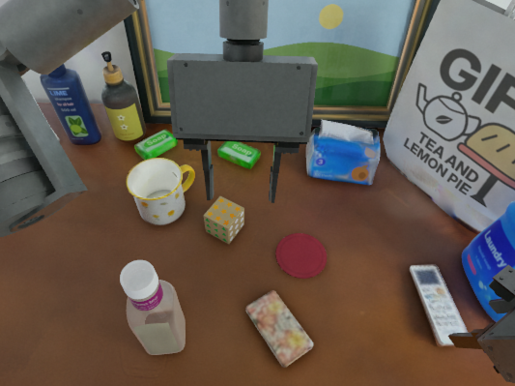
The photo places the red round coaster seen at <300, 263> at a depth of 26 inches.
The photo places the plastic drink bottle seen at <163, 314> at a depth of 18 inches.
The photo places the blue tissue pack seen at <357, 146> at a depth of 29 inches.
